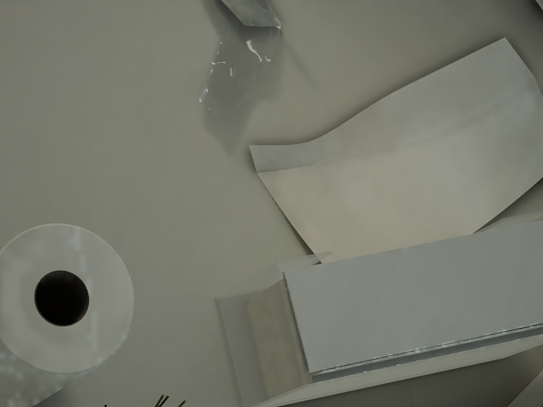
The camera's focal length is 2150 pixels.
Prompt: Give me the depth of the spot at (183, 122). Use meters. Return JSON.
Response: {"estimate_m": 1.94}

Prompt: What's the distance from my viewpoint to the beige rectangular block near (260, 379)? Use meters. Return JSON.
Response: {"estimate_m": 1.83}

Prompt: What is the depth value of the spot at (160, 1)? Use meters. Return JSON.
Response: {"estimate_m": 1.96}

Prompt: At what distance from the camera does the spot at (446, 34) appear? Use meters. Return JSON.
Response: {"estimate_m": 2.04}

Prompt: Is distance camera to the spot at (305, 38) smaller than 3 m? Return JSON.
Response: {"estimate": true}

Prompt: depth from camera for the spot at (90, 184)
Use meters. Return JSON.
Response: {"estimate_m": 1.90}

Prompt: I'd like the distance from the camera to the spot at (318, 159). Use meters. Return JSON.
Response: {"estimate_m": 1.97}

